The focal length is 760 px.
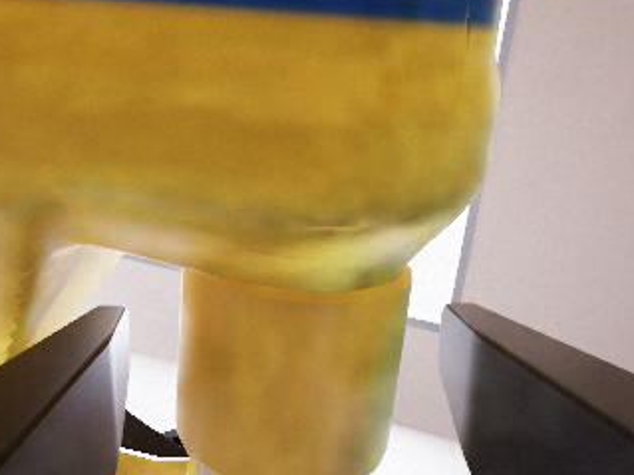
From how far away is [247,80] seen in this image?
71mm

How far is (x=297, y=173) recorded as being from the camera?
72 mm

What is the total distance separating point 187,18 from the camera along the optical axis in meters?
0.071

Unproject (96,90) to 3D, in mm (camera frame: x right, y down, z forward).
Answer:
(-22, -15, 73)

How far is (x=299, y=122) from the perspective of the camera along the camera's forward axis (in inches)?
2.79

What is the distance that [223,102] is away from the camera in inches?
2.80

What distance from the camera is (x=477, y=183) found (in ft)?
0.261

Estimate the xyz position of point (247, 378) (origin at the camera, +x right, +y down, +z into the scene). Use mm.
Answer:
(-10, 18, 99)

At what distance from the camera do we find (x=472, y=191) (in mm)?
80

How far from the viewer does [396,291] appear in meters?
0.102

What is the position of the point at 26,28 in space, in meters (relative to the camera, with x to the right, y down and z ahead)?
(-0.030, -0.021, 0.073)

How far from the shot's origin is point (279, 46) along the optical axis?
0.231ft
